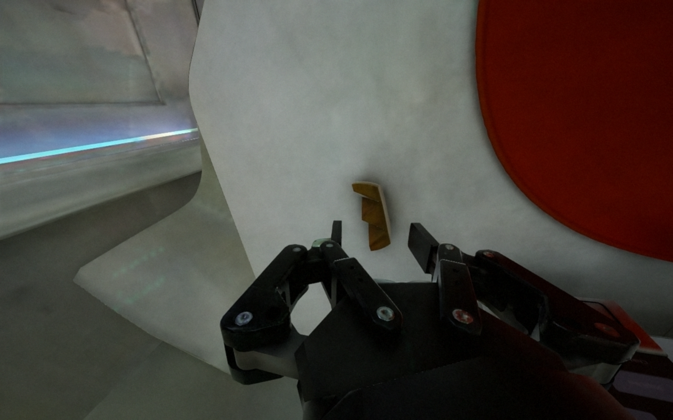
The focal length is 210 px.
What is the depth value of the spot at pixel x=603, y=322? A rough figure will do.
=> 0.07 m.
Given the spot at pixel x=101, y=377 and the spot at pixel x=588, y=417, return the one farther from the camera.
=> The spot at pixel x=101, y=377.
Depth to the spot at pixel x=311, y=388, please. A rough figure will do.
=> 0.06 m.
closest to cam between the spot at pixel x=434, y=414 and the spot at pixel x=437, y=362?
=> The spot at pixel x=434, y=414.
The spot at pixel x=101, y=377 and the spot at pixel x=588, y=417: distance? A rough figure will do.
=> 0.95 m.
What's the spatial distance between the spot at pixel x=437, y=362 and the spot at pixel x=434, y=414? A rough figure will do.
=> 0.04 m.
